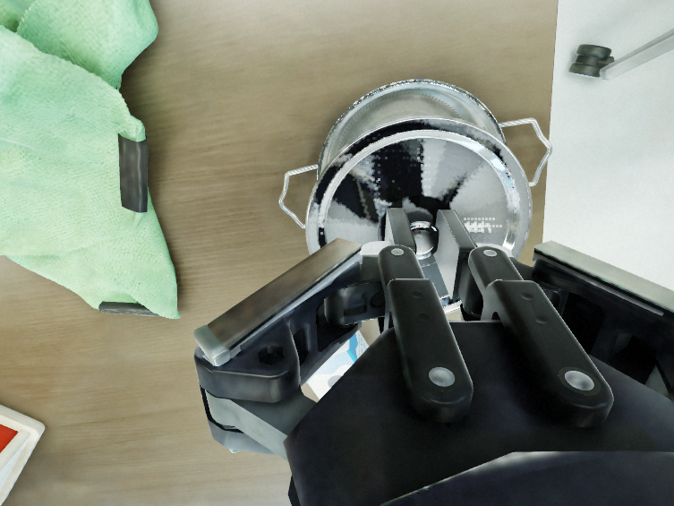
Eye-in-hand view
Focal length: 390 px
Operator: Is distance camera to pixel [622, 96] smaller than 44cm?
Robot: No.
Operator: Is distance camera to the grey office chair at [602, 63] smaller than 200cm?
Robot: Yes.
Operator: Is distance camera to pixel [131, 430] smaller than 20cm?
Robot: No.
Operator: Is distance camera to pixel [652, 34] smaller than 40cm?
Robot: No.
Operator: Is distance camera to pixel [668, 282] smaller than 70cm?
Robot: No.
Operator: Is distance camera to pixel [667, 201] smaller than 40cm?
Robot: No.
